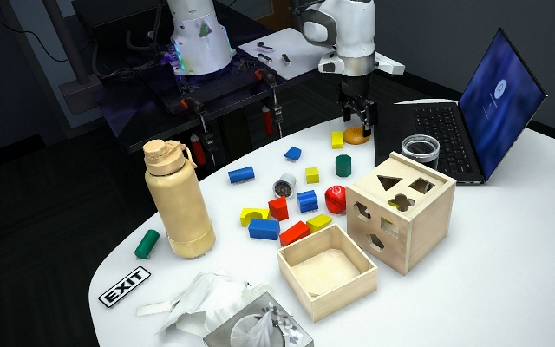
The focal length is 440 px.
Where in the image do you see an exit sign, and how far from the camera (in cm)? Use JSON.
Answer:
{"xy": [116, 290], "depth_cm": 85.5}

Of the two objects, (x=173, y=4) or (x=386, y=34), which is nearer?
(x=173, y=4)

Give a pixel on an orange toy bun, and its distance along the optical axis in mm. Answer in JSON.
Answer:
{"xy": [354, 134], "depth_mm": 1143}

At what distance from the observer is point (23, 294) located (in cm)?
179.7

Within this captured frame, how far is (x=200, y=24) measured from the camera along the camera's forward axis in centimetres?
110.2

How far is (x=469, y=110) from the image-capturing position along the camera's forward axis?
3.701 feet

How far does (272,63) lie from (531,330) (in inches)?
34.57

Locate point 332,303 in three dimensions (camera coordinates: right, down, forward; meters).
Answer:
(0.093, 0.219, 0.741)

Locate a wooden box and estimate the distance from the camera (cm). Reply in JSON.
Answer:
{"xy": [323, 284], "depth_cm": 80.5}

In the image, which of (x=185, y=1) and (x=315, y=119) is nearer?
(x=185, y=1)

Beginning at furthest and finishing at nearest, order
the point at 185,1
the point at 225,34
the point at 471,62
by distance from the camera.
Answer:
1. the point at 471,62
2. the point at 225,34
3. the point at 185,1

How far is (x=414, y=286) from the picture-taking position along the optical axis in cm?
78.2

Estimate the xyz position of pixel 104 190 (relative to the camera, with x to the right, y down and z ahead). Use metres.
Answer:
(-0.902, 0.088, 2.287)

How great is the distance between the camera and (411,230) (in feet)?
2.409

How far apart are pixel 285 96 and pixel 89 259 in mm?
1544

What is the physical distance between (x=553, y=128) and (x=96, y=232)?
2.201 m

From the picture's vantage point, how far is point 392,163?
2.802 feet

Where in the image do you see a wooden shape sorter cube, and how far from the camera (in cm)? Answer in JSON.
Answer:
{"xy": [392, 251], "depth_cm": 79.0}

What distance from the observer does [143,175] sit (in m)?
2.347

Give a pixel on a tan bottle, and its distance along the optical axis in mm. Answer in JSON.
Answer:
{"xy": [184, 186], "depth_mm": 796}

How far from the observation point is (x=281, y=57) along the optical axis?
1.255 meters

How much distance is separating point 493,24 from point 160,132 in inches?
70.42
